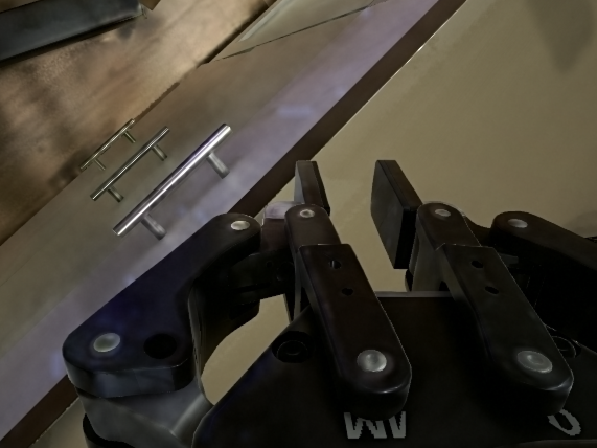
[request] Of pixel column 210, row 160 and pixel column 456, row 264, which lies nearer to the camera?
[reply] Pixel column 456, row 264.
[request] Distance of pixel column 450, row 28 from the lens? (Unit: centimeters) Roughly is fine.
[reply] 34 cm.
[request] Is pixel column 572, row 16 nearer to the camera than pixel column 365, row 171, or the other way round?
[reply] Pixel column 365, row 171.
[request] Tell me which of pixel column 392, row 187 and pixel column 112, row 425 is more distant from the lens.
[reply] Pixel column 392, row 187.
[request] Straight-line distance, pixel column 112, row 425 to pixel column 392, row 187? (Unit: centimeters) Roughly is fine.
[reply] 10 cm.
